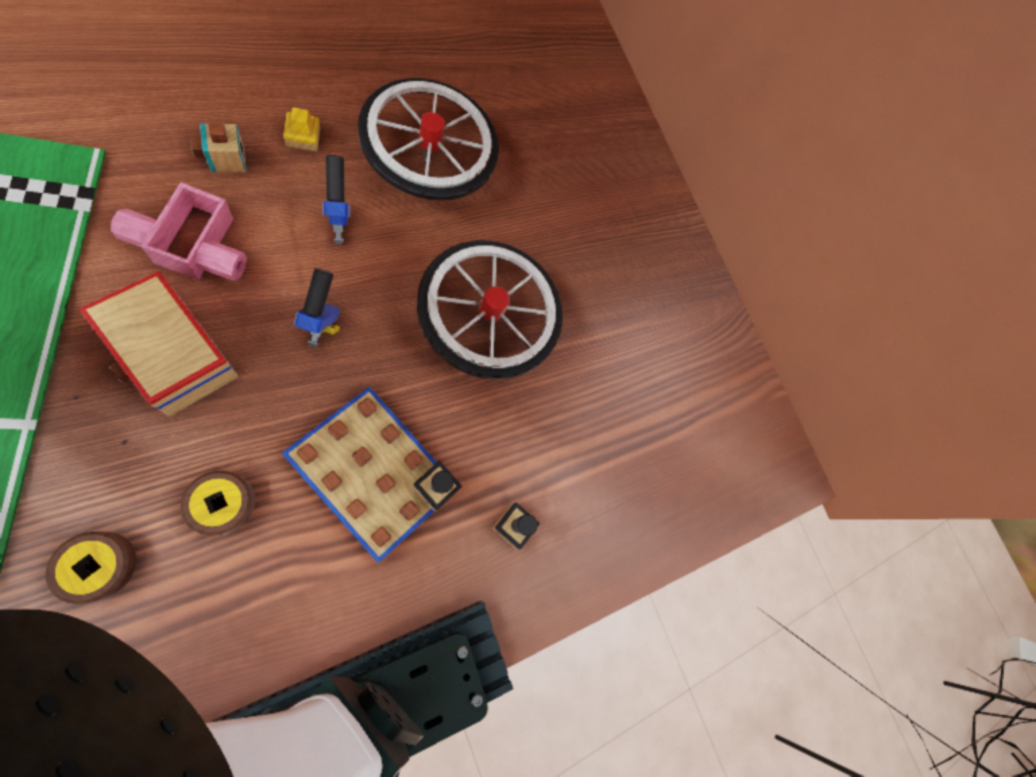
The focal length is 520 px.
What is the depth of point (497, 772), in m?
1.253
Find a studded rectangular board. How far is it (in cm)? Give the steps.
Pixel: (366, 497)
Endpoints: (325, 419), (419, 526)
Size in pixels = sqrt((419 - 325)^2 + (526 - 419)^2) = 142 px
Actual size: about 12.7 cm
Depth = focal length * actual size / size in pixels = 520 * 12.7 / 142 = 46.5 cm
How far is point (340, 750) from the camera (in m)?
0.248
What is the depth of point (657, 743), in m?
1.372
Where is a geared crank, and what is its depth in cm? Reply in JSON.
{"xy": [319, 313], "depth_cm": 43.8}
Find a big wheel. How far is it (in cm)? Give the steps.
Pixel: (436, 328)
Endpoints: (417, 309), (562, 309)
Size in pixels = 562 - 417 = 145 px
Actual size: about 14.8 cm
Depth = focal length * actual size / size in pixels = 520 * 14.8 / 145 = 53.1 cm
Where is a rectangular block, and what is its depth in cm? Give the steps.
Pixel: (126, 317)
Endpoints: (119, 290), (191, 387)
Size in pixels = sqrt((191 - 119)^2 + (387 - 290)^2) = 121 px
Actual size: about 9.7 cm
Depth = focal length * actual size / size in pixels = 520 * 9.7 / 121 = 41.7 cm
